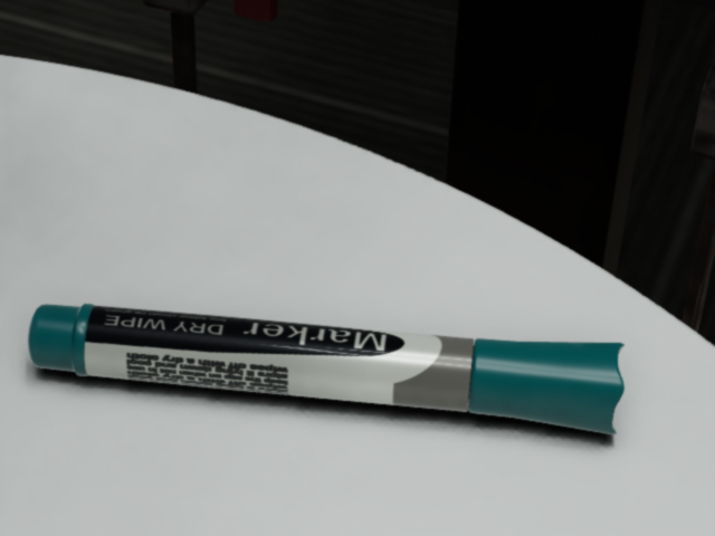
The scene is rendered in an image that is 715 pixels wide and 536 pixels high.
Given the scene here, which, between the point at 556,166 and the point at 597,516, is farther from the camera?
the point at 556,166

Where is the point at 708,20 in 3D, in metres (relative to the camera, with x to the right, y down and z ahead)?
(0.321, -0.226, 1.765)

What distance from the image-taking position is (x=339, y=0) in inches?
69.75

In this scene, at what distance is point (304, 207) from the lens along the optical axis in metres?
0.473

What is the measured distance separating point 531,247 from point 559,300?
0.062ft

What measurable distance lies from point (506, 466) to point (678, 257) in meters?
1.143

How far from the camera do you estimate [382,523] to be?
1.319ft

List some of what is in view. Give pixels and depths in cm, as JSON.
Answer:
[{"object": "teal marker", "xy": [550, 373], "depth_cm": 41.1}]

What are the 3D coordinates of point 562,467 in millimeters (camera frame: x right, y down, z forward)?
(44, 43, 414)

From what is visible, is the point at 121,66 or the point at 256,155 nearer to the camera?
the point at 256,155

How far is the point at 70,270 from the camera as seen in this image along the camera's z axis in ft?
1.490

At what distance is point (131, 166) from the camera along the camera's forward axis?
0.482m

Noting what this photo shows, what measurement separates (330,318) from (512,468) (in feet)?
0.194

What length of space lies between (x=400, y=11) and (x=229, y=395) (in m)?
1.362

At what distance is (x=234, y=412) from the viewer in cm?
42.3

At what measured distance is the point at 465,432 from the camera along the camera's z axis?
0.421 metres

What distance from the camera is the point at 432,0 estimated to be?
1.776m

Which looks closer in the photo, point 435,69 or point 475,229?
point 475,229
